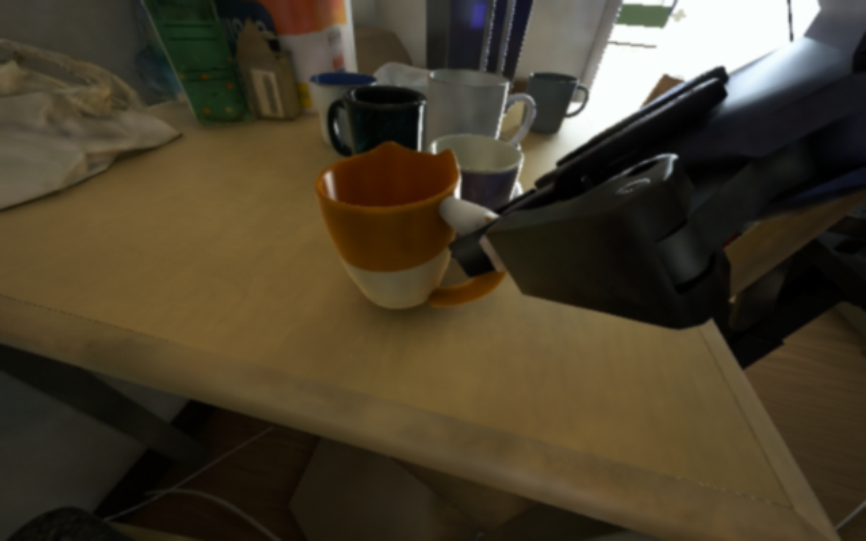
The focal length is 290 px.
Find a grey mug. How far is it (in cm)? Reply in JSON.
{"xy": [555, 103], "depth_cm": 52.8}
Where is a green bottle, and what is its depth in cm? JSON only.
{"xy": [198, 23], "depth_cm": 42.7}
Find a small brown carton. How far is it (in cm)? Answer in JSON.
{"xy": [267, 75], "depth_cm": 49.4}
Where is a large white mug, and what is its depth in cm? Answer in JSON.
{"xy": [464, 92], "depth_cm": 28.8}
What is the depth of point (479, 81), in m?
0.35
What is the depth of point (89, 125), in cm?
37.7
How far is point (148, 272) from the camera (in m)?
0.25
